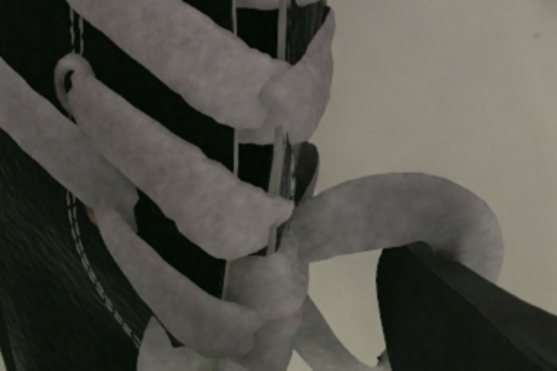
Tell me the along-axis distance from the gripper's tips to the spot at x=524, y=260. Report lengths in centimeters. 4.1 centimeters.
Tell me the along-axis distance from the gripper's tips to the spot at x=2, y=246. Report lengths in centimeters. 1.2 centimeters.
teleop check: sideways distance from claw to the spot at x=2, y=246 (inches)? 1.0 inches left.
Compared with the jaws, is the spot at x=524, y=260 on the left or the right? Right.
